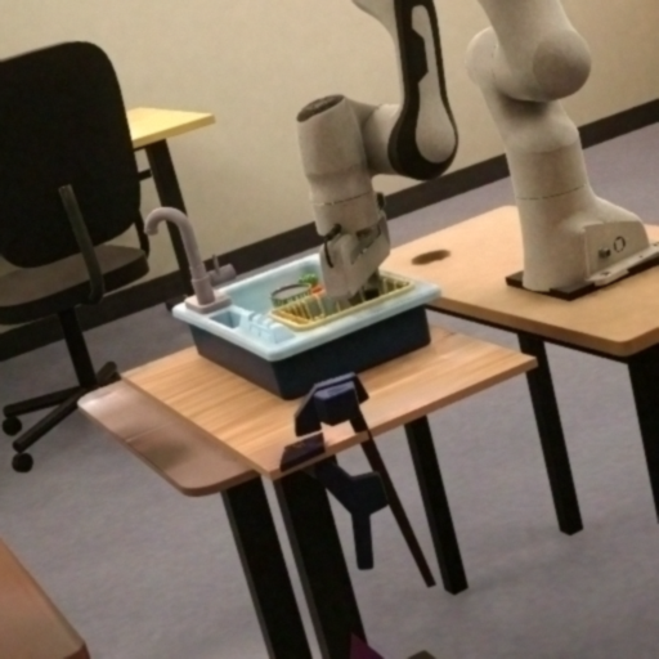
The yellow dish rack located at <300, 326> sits 6.2 feet from the camera.
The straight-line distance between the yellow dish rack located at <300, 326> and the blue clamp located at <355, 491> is 0.9 feet.
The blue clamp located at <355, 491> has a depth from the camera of 5.6 feet.
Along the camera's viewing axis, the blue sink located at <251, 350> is 6.2 feet out.
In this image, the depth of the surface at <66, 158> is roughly 12.3 feet.
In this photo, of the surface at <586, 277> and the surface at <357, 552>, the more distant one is the surface at <586, 277>.
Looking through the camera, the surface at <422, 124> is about 6.0 feet away.
